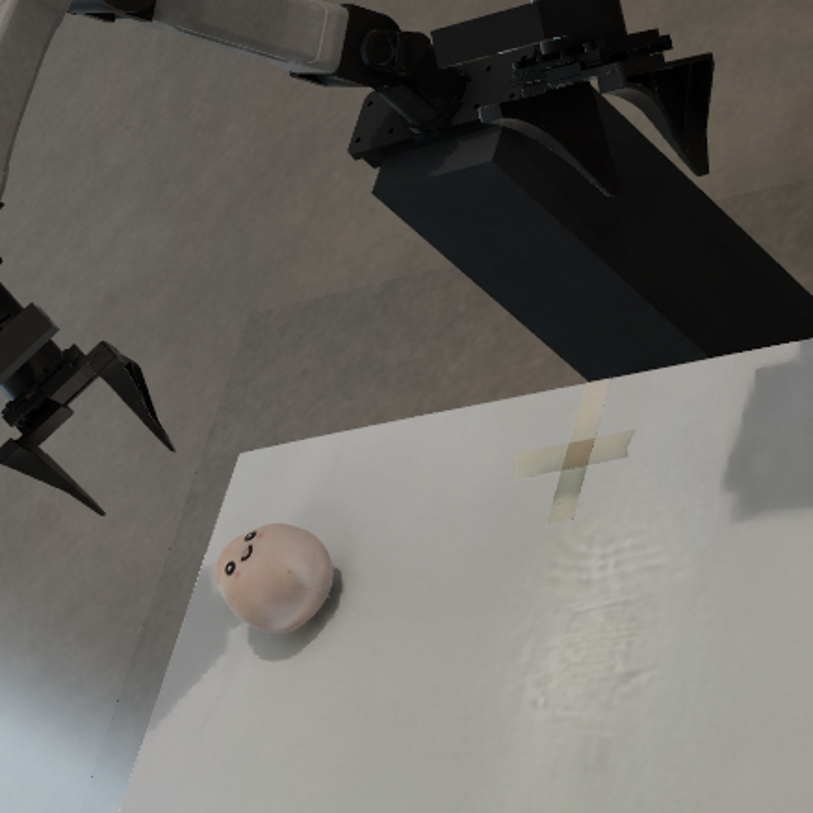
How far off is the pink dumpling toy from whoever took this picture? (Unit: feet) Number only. 8.1
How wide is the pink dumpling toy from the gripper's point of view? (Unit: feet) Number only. 0.3
